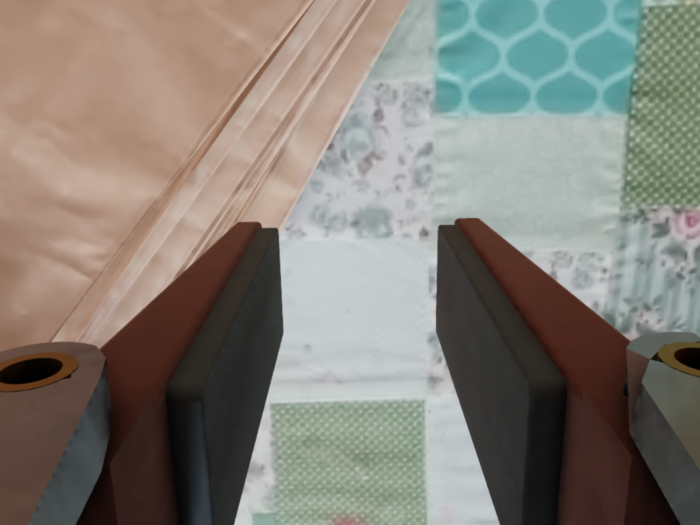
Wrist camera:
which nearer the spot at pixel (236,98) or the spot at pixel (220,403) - The spot at pixel (220,403)
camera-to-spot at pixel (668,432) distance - 3.6 cm
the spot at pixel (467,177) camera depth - 29.8 cm
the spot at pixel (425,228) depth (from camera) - 30.5 cm
